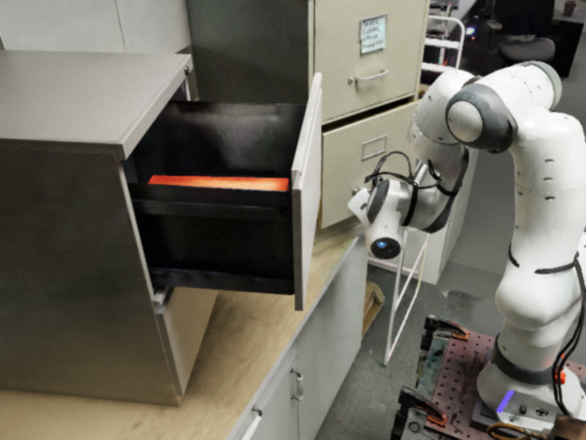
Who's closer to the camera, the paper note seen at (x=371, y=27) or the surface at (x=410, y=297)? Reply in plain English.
The paper note seen at (x=371, y=27) is closer to the camera.
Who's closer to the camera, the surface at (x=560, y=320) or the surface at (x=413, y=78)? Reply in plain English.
The surface at (x=560, y=320) is closer to the camera.
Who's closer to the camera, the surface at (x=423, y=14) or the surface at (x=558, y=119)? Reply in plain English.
The surface at (x=558, y=119) is closer to the camera.
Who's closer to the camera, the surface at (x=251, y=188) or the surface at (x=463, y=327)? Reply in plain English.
The surface at (x=251, y=188) is closer to the camera.
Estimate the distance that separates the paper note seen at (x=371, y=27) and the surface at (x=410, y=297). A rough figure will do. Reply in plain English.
Roughly 1.7 m in a straight line.
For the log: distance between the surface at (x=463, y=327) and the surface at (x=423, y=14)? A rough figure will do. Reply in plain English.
Close to 0.8 m.
